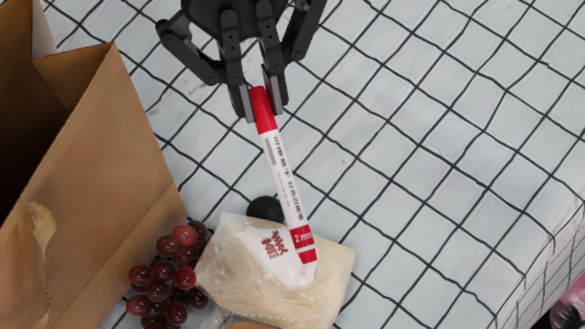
does the dark red grapes near (167, 314) sit further than 2 m away from the lens
Answer: no
Point (75, 83) vs point (79, 37), which is nearer the lens?
Answer: point (75, 83)
Depth check: is point (568, 104) in front of point (88, 182) from the camera's point of view?
Answer: no
